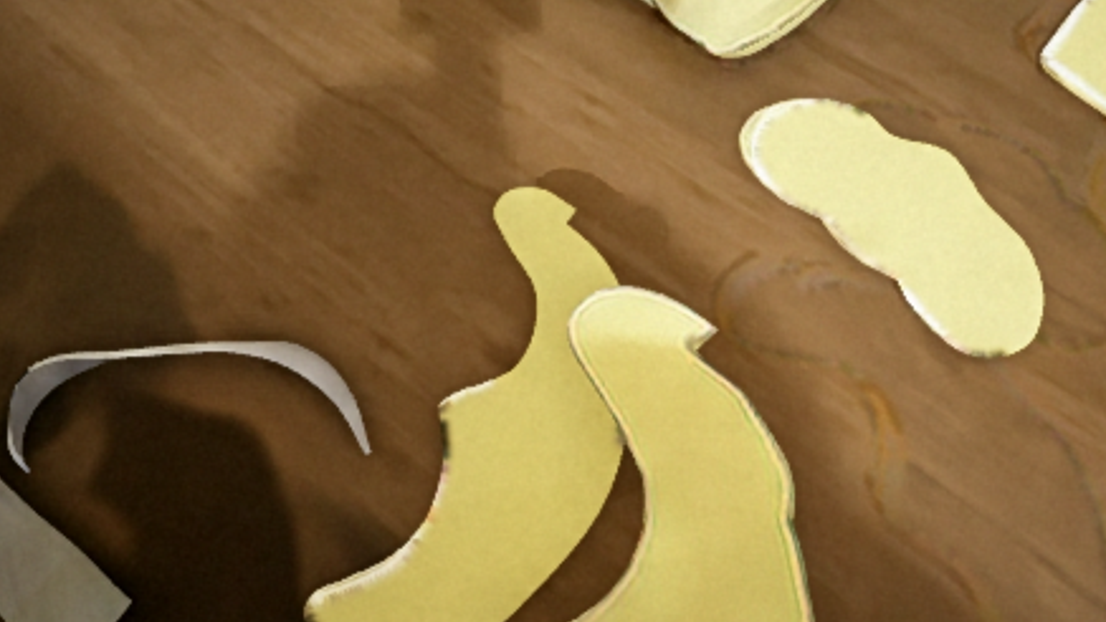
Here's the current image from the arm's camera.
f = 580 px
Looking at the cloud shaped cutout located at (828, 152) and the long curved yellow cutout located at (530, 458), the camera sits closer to the long curved yellow cutout.
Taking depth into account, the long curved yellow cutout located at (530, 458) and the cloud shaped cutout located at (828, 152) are 135 mm apart.
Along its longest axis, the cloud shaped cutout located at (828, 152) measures 103 mm.
